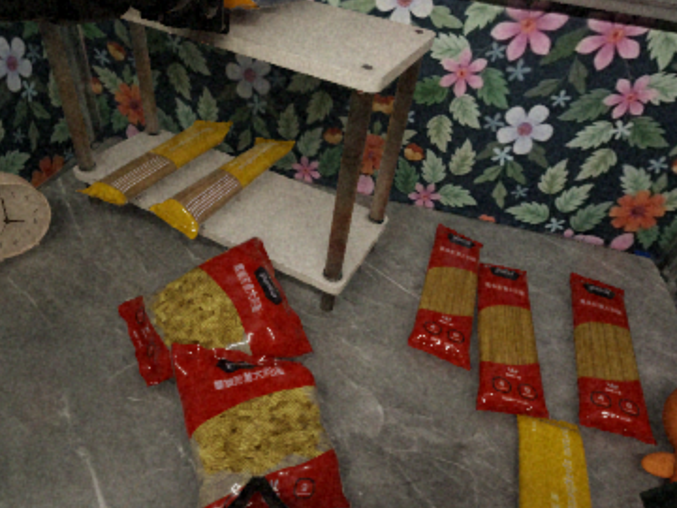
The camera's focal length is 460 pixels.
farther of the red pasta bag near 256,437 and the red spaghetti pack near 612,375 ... The red spaghetti pack.
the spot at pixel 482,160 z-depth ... 88 cm.
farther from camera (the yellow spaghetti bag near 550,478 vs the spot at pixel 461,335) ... The spot at pixel 461,335.
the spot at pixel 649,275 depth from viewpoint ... 86 cm.
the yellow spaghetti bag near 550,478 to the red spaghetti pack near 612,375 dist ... 20 cm.
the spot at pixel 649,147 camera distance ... 81 cm.
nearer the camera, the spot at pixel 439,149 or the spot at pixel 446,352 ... The spot at pixel 446,352.
